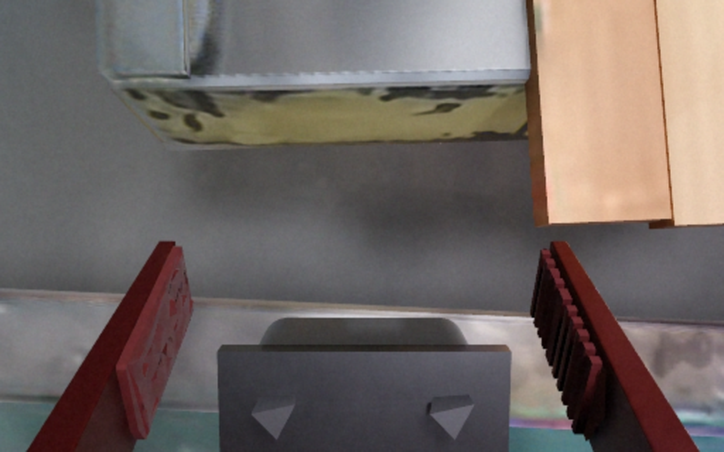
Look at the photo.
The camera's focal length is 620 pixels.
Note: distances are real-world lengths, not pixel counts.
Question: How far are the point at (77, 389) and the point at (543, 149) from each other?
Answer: 178 mm.

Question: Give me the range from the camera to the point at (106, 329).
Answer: 126 mm.

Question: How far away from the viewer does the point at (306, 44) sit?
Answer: 238 mm.

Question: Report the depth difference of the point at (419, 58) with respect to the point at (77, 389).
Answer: 128 mm.

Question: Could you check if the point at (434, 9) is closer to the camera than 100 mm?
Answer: No.

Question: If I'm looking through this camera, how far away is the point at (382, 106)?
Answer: 270 mm.

